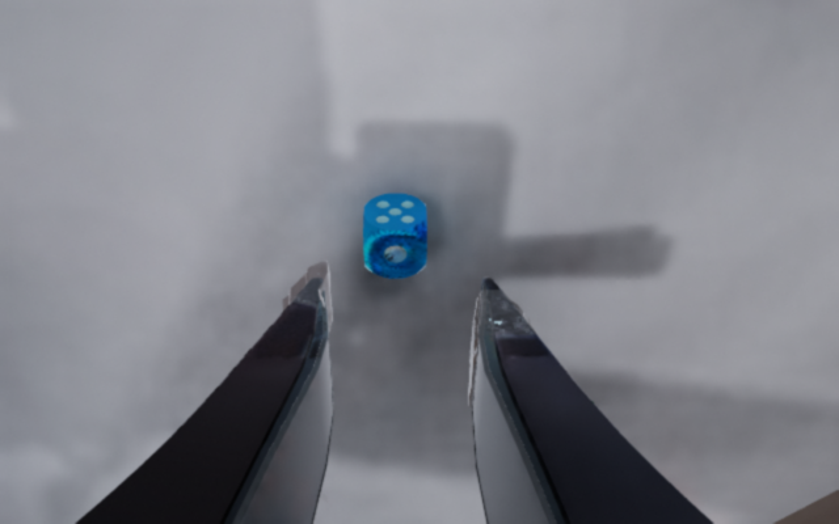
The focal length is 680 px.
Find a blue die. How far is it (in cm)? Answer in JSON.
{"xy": [395, 235], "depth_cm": 12.6}
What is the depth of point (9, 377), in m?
0.170
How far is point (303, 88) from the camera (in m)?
0.120
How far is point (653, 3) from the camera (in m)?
0.112
